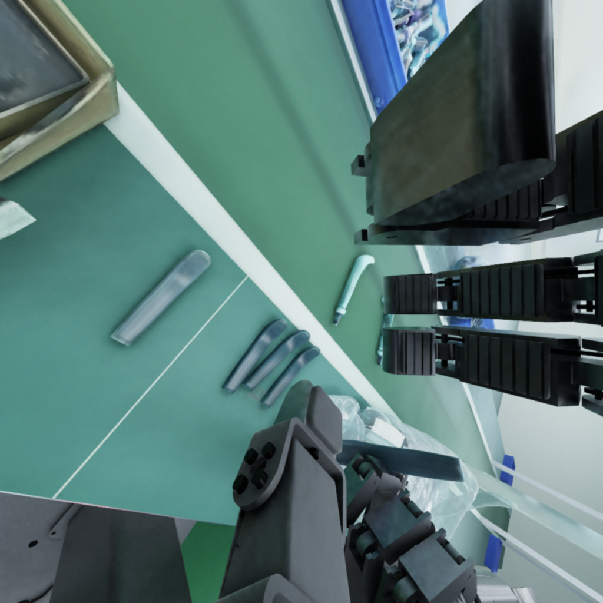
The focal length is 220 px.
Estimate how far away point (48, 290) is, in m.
0.196
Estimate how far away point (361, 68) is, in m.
0.431
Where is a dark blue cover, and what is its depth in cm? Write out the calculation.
Position in the image: (272, 328)
Endpoints: (224, 389), (282, 319)
Size in pixels = sqrt((282 - 224)**2 + (389 - 319)**2) = 91 px
True size ~ 12.6 cm
Distance = focal length * true size / size in pixels = 220 * 12.6 / 91 = 30.5 cm
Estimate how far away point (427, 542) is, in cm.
17.3
